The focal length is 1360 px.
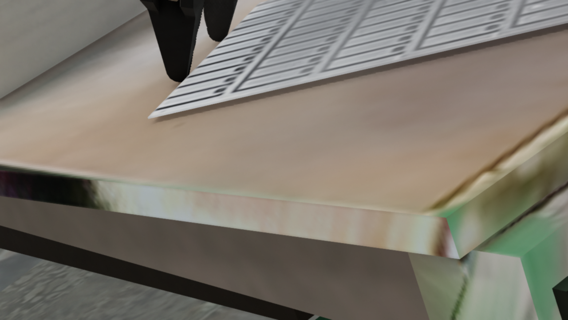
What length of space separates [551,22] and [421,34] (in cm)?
5.0

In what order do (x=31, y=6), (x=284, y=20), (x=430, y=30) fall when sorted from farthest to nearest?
(x=31, y=6)
(x=284, y=20)
(x=430, y=30)

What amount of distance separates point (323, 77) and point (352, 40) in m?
0.034

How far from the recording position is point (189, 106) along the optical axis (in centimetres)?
45.8

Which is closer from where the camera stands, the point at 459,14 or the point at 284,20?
the point at 459,14

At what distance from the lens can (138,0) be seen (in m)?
0.639

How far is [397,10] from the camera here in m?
0.480

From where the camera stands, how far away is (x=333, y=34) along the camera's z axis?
18.91 inches

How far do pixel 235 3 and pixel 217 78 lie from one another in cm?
6.2

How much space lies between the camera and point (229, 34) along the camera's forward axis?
53.4cm

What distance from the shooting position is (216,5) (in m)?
0.531

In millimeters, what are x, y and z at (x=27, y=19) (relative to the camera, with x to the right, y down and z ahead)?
(-111, -61, 589)

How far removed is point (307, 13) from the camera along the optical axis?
1.711ft

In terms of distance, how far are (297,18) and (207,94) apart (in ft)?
0.232

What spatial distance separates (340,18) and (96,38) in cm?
16.1

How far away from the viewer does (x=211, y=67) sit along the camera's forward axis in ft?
1.627

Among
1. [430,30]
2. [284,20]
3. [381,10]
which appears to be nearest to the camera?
[430,30]

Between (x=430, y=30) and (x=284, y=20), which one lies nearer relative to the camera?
(x=430, y=30)

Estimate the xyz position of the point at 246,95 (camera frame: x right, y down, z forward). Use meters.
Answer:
(-0.013, -0.021, 0.448)

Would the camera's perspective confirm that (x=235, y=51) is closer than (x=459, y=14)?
No

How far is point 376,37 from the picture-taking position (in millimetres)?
458

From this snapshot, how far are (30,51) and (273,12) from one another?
0.116 metres

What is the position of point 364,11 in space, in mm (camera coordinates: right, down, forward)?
(29, -54, 495)
